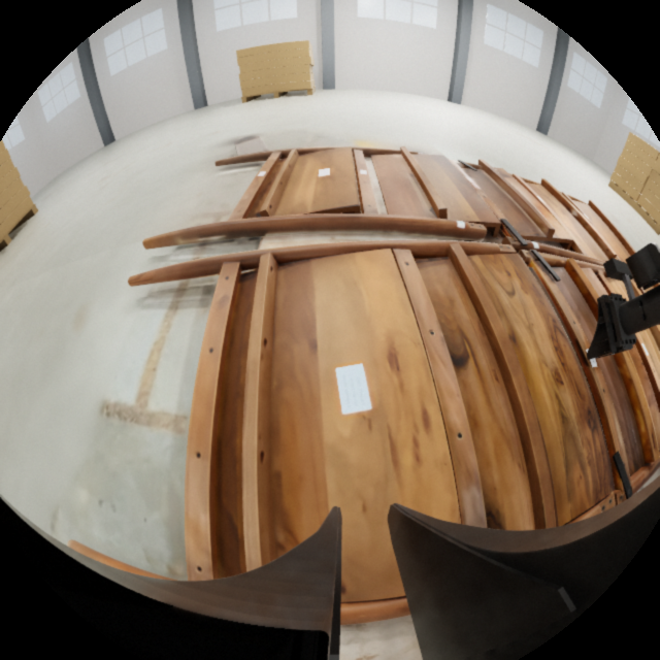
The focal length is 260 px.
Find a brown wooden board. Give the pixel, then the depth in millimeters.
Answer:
(424,193), 645 millimeters

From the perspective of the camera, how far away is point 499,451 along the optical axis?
0.277m

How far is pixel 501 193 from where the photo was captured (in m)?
0.701

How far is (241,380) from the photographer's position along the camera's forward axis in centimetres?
35.0

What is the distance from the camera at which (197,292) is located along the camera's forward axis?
1.635 feet

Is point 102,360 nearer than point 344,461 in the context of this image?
No

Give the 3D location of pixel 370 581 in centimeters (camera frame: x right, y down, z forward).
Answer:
(4.4, 27.4, 18.9)

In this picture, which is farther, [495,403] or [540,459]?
[495,403]

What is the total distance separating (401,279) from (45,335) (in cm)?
96.4

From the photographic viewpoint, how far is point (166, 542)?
0.235 m

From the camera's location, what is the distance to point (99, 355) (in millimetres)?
411

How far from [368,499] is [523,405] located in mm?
236

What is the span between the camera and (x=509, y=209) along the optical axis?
63.9cm

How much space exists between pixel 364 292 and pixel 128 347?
0.476m

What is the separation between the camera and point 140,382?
382 millimetres

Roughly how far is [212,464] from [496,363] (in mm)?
427

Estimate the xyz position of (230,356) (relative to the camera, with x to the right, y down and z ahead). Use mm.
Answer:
(-150, 40, 375)

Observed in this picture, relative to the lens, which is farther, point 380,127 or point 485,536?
point 380,127
